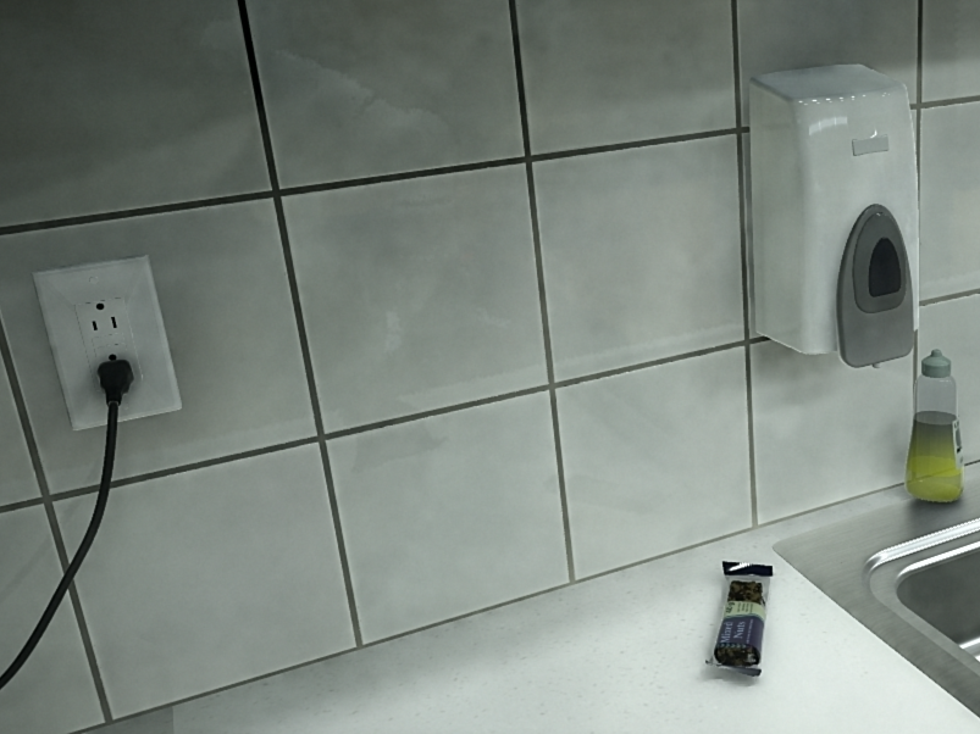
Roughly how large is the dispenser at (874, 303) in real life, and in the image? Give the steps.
Physical size: about 14.6 cm
Edge pixels: (874, 203), (874, 367)
Size in the image = 367 - 203 = 164 px
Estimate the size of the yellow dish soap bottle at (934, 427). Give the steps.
Physical size: about 13.1 cm
Edge pixels: (934, 377), (934, 501)
Size in the image = 501 - 377 = 124 px
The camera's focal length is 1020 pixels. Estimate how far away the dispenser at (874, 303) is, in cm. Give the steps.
Distance from the camera = focal length * physical size / size in the image = 1020 * 14.6 / 164 = 90.8 cm
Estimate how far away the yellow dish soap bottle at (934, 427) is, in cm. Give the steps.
Distance from the camera = focal length * physical size / size in the image = 1020 * 13.1 / 124 = 107.8 cm
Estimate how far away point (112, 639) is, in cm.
80.7
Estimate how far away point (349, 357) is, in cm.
82.7
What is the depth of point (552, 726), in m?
0.781
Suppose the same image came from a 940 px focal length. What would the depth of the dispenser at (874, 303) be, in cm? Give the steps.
Distance from the camera = focal length * physical size / size in the image = 940 * 14.6 / 164 = 83.7 cm
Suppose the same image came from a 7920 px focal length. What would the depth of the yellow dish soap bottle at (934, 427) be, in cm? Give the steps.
Distance from the camera = focal length * physical size / size in the image = 7920 * 13.1 / 124 = 836.7 cm
